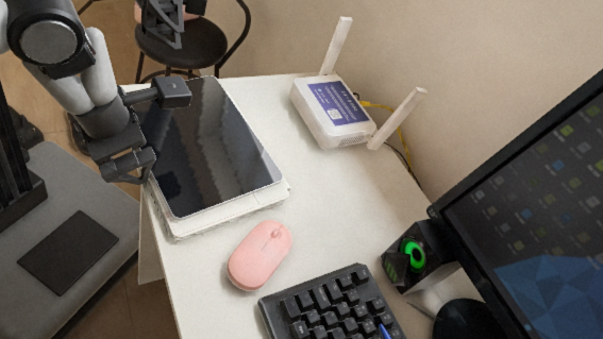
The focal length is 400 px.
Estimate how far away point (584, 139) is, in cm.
39.8
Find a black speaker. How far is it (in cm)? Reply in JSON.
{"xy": [415, 248], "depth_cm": 53.4}
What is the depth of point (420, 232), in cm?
51.1
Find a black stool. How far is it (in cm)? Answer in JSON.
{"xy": [206, 35], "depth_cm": 131.2}
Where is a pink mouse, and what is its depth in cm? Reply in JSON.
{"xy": [240, 266], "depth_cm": 50.6}
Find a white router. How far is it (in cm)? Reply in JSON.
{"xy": [339, 109], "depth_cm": 72.6}
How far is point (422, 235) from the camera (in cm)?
50.7
